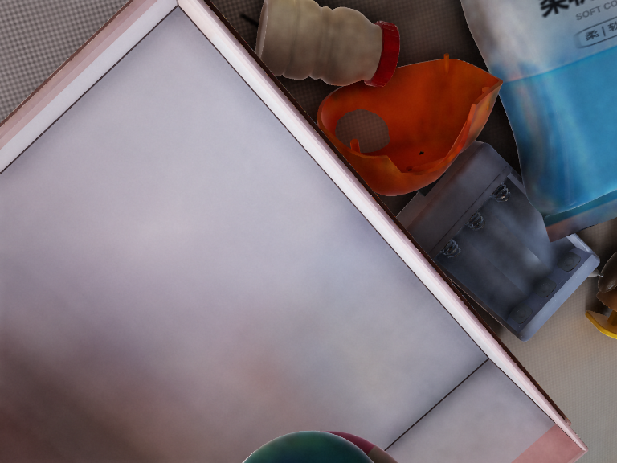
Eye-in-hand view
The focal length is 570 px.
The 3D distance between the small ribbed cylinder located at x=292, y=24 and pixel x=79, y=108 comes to 8 centimetres.
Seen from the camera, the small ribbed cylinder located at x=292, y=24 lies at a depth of 18 centimetres.
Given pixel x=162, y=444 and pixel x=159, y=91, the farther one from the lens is pixel x=162, y=444.
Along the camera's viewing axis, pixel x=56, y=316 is 21 centimetres out.
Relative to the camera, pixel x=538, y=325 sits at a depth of 24 centimetres.
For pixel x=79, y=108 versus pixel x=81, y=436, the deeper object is pixel x=81, y=436.
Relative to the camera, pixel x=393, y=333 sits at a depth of 24 centimetres.
